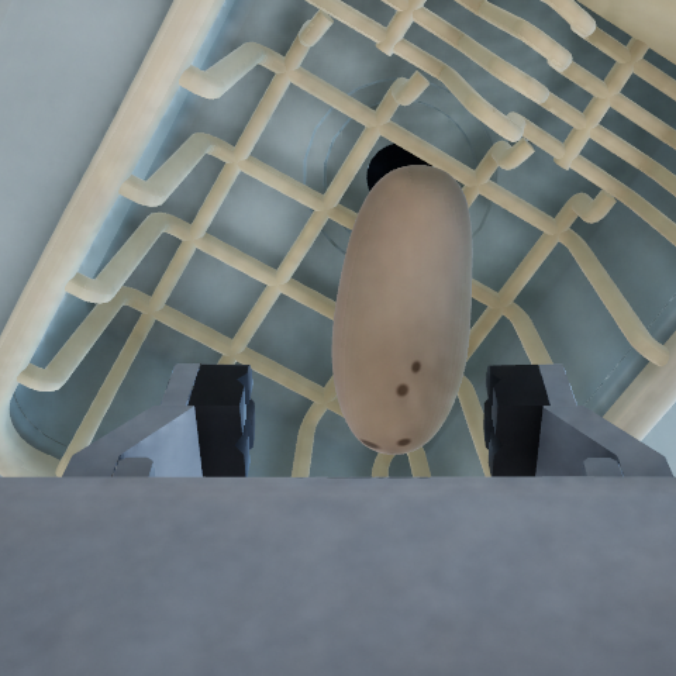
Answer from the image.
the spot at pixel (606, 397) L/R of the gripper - Right.
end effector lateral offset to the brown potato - Right by 0.4 cm.
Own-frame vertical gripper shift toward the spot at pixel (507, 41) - Up.
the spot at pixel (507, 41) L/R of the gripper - Right.
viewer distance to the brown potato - 21.8 cm.
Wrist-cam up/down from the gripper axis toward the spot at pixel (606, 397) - Down.
